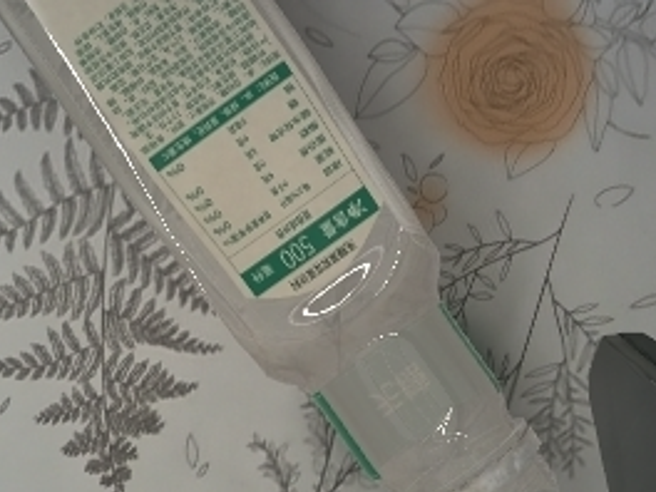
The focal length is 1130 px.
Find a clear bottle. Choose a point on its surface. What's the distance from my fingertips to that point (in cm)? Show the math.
Where the fingertips would meet: at (281, 322), depth ≈ 14.8 cm
Clear bottle: at (441, 438), depth ≈ 27.4 cm
Ahead = object depth - fingertip depth = 27.4 - 14.8 = 12.6 cm
Right of the fingertips ≈ 3.9 cm
Down from the fingertips ≈ 2.4 cm
Distance = sqrt(ahead^2 + right^2 + down^2) = sqrt(12.6^2 + 3.9^2 + 2.4^2) = 13.4 cm
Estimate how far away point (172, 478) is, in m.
0.326
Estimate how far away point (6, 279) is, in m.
0.330
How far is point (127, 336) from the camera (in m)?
0.327
